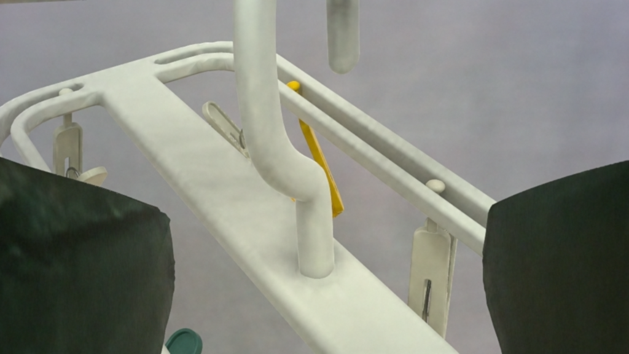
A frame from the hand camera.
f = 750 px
[INFO] the point at <273, 114> to the white hanger at <329, 313> dist: 62mm
[INFO] the point at <502, 14> / the point at <352, 299> distance: 388mm
[INFO] distance from camera to the white hanger at <329, 313>: 193mm
[INFO] the point at <502, 14> distance from viewpoint: 533mm
[INFO] the point at <19, 11> z distance from camera: 442mm
